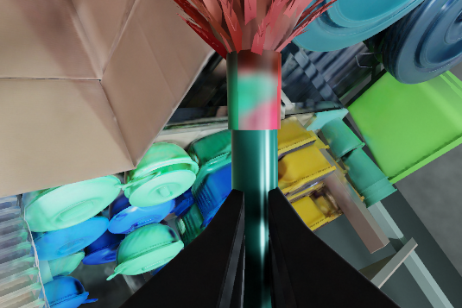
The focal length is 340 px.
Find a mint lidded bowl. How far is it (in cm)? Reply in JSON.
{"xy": [157, 191], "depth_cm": 89.2}
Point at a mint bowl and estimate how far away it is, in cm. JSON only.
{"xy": [163, 235], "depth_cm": 95.0}
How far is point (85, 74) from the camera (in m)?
0.722
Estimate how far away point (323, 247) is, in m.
0.069
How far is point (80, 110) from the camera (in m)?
0.658
